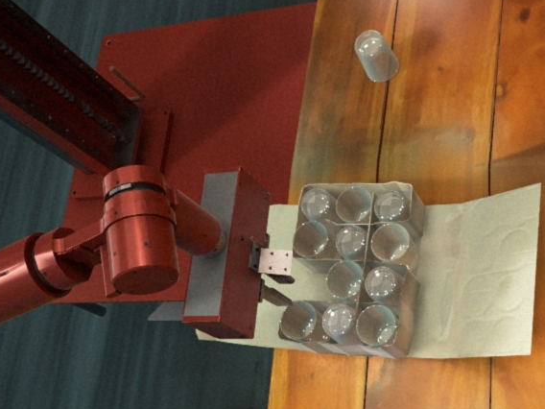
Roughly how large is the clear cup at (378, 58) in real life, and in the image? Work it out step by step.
Actual size ≈ 7.8 cm
Edge pixels: (365, 31), (389, 79)
Size in pixels = √((389 − 365)² + (79 − 31)²) = 54 px
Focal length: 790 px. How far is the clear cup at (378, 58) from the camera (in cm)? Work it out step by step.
Distance from the camera = focal length × actual size ÷ size in pixels = 790 × 7.8 ÷ 54 = 114.1 cm
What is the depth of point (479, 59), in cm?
108.8
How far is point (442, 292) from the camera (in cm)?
98.1
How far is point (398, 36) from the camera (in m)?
1.147
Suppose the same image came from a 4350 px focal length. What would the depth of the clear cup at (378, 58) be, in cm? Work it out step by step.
Distance from the camera = focal length × actual size ÷ size in pixels = 4350 × 7.8 ÷ 54 = 628.3 cm
